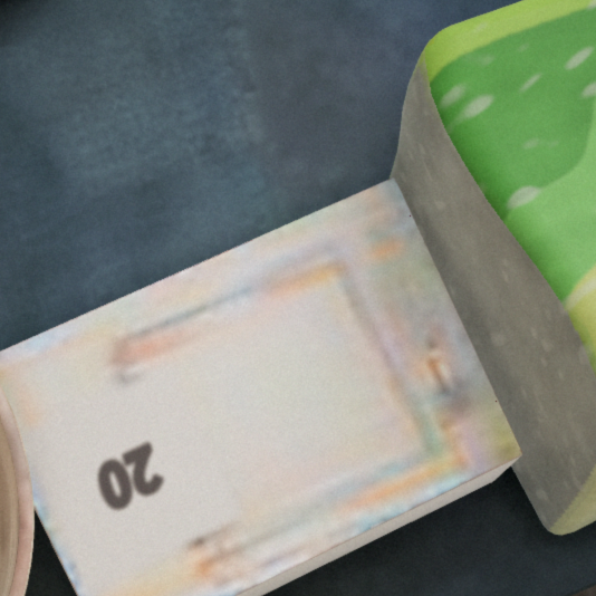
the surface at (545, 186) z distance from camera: 30 centimetres
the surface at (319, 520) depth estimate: 32 centimetres
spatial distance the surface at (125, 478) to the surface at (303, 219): 7 centimetres
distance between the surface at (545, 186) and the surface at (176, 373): 9 centimetres
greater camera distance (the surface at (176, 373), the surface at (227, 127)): The surface at (227, 127)
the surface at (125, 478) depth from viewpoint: 32 centimetres
